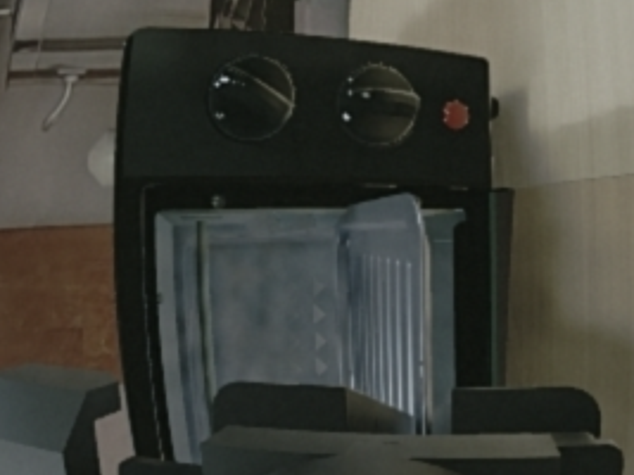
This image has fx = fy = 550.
What's the camera's distance to point x=511, y=160? Use inches. No need to be exact.
about 11 inches
Say how much deeper point x=298, y=336 sits than point x=354, y=435. Use inches. No need to be exact.
about 14 inches
Point x=181, y=300 is how far from the camera? Use inches. No need to be exact.
about 16 inches
Can you tell how far point x=383, y=383 is from the camera? Use inches. No need to be exact.
about 8 inches
Who's farther from the camera here, point x=397, y=400 or point x=442, y=236?
point x=442, y=236
